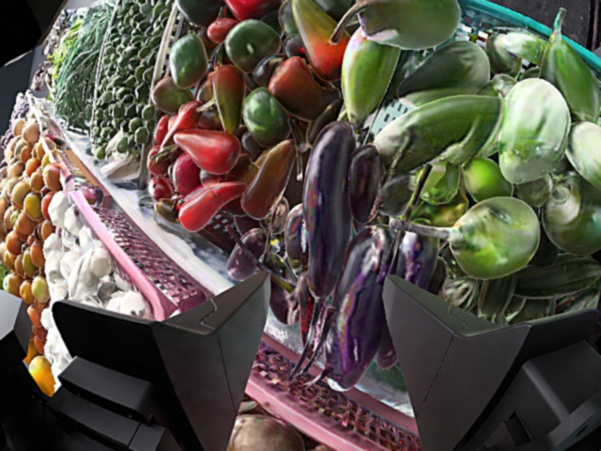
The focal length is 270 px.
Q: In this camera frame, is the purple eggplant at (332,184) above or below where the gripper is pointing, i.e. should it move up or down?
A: up
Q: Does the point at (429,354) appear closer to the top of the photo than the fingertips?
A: no
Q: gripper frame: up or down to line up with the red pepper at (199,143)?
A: up
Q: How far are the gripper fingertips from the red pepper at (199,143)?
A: 0.218 meters
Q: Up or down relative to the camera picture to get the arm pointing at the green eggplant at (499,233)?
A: up
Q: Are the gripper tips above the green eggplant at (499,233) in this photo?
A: no
